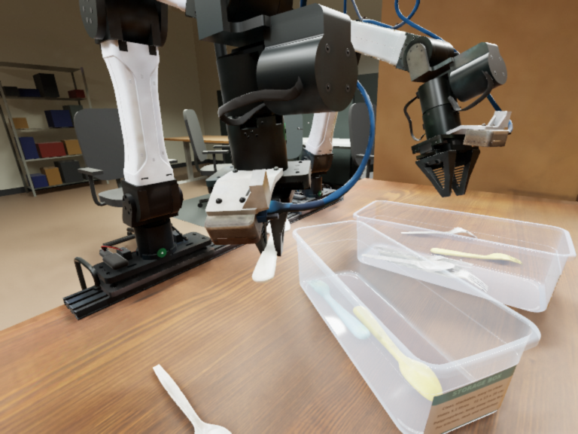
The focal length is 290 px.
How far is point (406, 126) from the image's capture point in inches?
45.86

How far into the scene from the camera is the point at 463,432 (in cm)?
27.0

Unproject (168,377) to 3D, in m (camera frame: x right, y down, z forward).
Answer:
(-0.135, 0.181, 0.329)

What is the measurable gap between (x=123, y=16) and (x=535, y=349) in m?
0.67

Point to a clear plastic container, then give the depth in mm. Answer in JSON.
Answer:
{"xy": [399, 328], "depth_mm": 400}

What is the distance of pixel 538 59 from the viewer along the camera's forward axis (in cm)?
88.0

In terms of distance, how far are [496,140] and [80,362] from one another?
0.64 m

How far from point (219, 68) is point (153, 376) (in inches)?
13.29

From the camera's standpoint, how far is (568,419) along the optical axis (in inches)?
10.98

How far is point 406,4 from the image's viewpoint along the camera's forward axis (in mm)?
1037

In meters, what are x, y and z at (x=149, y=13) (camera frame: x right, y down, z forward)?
(-0.189, -0.275, 0.397)

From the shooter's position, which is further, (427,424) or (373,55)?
(373,55)

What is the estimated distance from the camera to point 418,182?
1203mm

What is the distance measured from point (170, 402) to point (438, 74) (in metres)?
0.63

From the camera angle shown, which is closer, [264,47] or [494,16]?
[264,47]

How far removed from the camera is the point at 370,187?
1.18 m

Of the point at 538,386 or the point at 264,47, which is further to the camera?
the point at 538,386

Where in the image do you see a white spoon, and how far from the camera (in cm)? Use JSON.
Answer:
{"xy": [215, 429], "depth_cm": 26.7}

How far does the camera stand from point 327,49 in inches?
7.85
